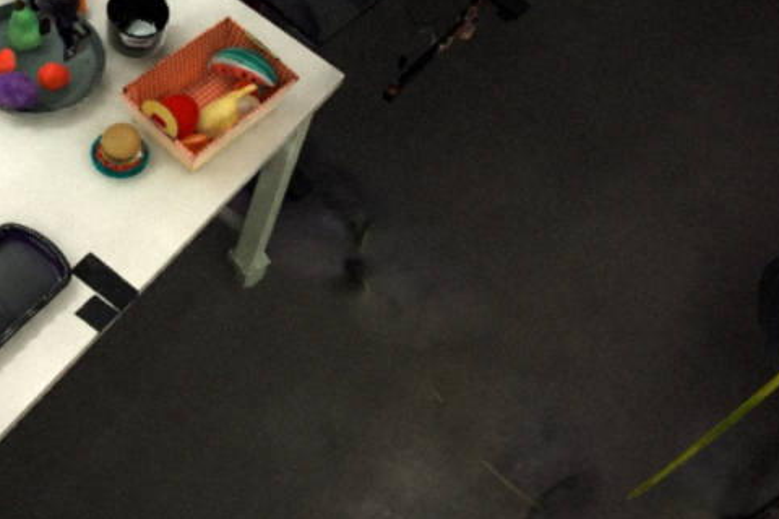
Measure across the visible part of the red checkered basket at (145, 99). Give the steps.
Physical size ≈ 26.2 cm
Edges: (151, 136), (262, 45)
Size in the image = √((262 - 151)² + (136 - 45)²) = 144 px
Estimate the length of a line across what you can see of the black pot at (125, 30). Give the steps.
Physical size ≈ 11.9 cm
Edges: (105, 12), (170, 12)
Size in the image = 170 - 105 = 65 px
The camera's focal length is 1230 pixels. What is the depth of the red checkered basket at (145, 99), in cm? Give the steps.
Distance from the camera = focal length × physical size / size in the image = 1230 × 26.2 / 144 = 223.8 cm
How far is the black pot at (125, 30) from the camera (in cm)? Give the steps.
Distance from the camera = focal length × physical size / size in the image = 1230 × 11.9 / 65 = 225.2 cm
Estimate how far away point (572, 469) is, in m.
2.825
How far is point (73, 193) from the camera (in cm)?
208.7
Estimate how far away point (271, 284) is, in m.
2.932
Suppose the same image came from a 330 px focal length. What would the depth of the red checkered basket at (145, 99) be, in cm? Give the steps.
Distance from the camera = focal length × physical size / size in the image = 330 × 26.2 / 144 = 60.0 cm
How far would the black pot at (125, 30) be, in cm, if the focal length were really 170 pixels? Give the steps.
Distance from the camera = focal length × physical size / size in the image = 170 × 11.9 / 65 = 31.1 cm
